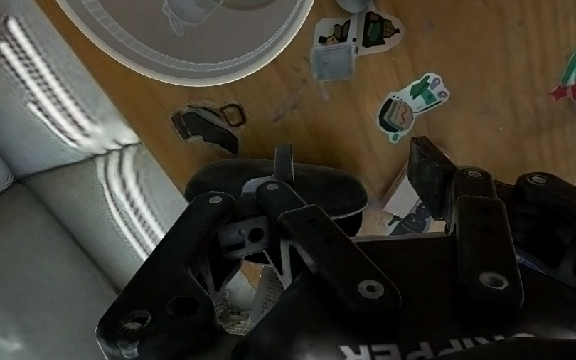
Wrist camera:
camera to the spot at (297, 40) longer than camera to the spot at (404, 259)?

Yes

Is the spot at (537, 56) nearer the camera than the spot at (436, 271), or is it the reverse?

The spot at (436, 271)

Is the spot at (332, 4) located more distant from the camera compared to the spot at (496, 144)?

No

Camera-to-spot at (237, 178) range?

29.1cm

Any idea how far the spot at (537, 56) is from the spot at (496, 144)?

7.6cm

Can you measure the spot at (237, 178) to the spot at (404, 259)?

21.3cm

